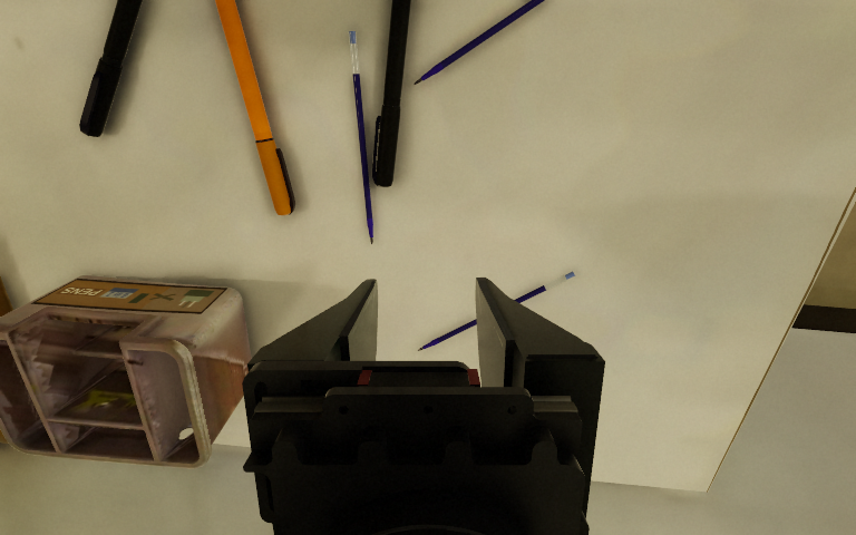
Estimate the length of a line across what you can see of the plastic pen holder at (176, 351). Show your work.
Actual span ≈ 12.6 cm
Opposite edges: (115, 462), (130, 279)
Span in pixels = √((130 − 115)² + (462 − 279)²) = 184 px
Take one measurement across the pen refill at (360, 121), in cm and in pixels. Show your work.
Actual span ≈ 13.1 cm
Opposite edges: (352, 31), (371, 244)
Span in pixels = √((371 − 352)² + (244 − 31)²) = 214 px
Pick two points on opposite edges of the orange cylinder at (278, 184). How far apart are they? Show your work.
Actual span ≈ 4.9 cm
Opposite edges: (266, 139), (287, 214)
Span in pixels = √((287 − 266)² + (214 − 139)²) = 78 px
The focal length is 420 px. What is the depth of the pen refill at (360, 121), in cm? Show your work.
Distance from the camera = focal length × actual span / span in pixels = 420 × 13.1 / 214 = 25.7 cm
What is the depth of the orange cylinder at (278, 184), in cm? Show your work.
Distance from the camera = focal length × actual span / span in pixels = 420 × 4.9 / 78 = 26.4 cm
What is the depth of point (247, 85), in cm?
25.2
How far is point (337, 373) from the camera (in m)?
0.110
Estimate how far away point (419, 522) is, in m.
0.091
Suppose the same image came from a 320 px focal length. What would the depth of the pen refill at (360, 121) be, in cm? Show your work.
Distance from the camera = focal length × actual span / span in pixels = 320 × 13.1 / 214 = 19.6 cm
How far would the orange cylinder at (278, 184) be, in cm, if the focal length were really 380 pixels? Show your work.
Distance from the camera = focal length × actual span / span in pixels = 380 × 4.9 / 78 = 23.9 cm
